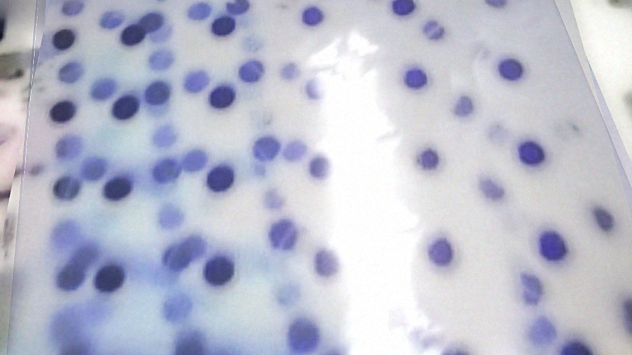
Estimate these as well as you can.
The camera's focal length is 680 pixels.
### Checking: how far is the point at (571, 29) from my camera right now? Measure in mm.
355

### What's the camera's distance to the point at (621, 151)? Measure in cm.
32.2

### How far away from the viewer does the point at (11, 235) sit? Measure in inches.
12.5

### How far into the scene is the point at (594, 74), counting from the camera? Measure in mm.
344

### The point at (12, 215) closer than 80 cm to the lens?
yep

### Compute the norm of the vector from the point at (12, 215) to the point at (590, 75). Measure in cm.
29.3

